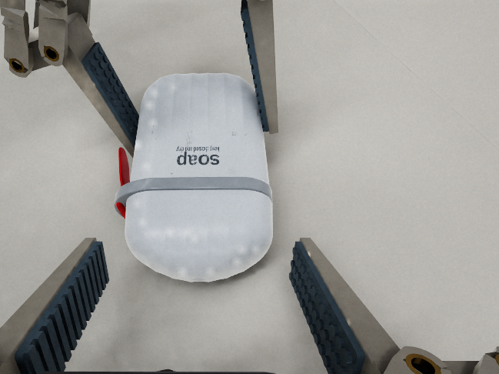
> If the hand keeps moving straight where it points, how far until the fingertips are level with the white soap case @ column 177, row 121? Measure in centimeters. Just the number.
2.8
> Is it an upward or downward move in the gripper's image to point at the spot at pixel column 340, row 104?
up
> Robot self-check: advance 4 cm in gripper direction; still short of the spot at pixel column 340, row 104? Return a boolean.
true
> What's the planar correction from the current tool axis to the white soap case @ column 177, row 121? Measure in centimeters. Just the number. Count right and down as positive.
[-1.0, -5.0]
> hmm, the spot at pixel column 410, row 58... left of my hand or right?
right
> Based on the hand-eye camera, up or down to aim at the spot at pixel column 410, row 58?
up
> After going 7.4 cm forward, am I still short of the spot at pixel column 410, row 58? Return a boolean.
true
